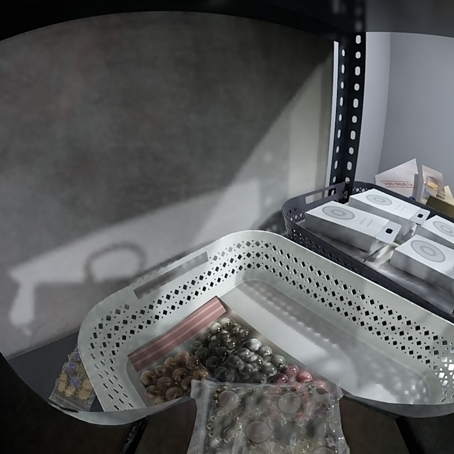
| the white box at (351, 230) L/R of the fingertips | right |
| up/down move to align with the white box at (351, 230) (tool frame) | 1.2 in up |
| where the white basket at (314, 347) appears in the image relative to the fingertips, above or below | above |
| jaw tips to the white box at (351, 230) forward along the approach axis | 9.2 in |
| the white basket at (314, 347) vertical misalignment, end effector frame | 3.0 in down |
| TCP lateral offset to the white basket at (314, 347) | 2.2 in to the right |
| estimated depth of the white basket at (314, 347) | 9.6 in |
